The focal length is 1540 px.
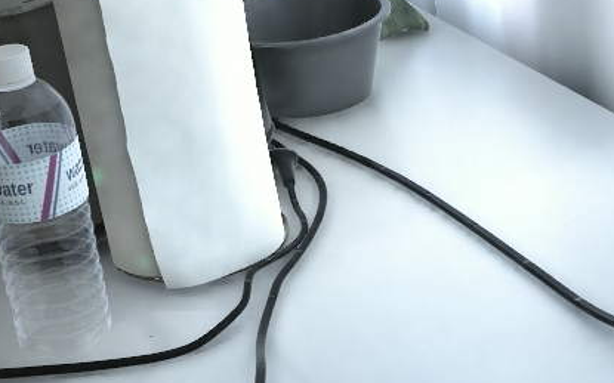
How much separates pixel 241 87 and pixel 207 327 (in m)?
0.155

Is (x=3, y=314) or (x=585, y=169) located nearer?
(x=3, y=314)

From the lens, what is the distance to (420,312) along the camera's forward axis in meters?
0.950

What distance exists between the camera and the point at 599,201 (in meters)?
1.060

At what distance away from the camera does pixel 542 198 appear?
1.076 metres

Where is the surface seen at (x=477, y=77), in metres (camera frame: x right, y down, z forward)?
(0.144, -0.097, 1.305)

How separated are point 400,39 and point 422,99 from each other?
0.522 feet

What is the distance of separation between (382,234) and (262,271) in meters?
0.090

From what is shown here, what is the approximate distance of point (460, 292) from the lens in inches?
38.12

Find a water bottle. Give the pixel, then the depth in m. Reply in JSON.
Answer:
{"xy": [11, 157], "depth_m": 0.889}

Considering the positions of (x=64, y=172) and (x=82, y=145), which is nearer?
(x=64, y=172)

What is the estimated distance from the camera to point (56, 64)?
1036mm

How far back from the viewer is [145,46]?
0.942m

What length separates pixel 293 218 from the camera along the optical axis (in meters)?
1.097

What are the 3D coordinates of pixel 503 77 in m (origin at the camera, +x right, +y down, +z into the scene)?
(0.166, -0.096, 1.297)

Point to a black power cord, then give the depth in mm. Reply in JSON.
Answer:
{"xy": [286, 161], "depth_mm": 1154}

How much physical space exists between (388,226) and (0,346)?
0.277m

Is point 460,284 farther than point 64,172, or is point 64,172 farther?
point 460,284

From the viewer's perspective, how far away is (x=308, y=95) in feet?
4.113
